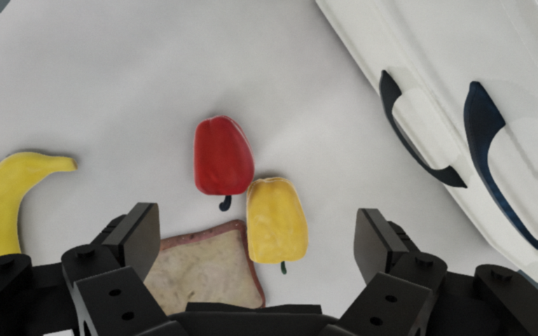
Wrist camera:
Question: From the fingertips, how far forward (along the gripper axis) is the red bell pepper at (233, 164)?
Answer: approx. 205 mm

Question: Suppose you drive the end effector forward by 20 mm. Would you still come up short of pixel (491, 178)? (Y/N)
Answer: Y

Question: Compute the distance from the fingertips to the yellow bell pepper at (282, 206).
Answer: approx. 225 mm

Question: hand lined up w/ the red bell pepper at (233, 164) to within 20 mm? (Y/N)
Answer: N

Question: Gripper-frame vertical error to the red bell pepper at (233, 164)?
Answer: down 33 mm

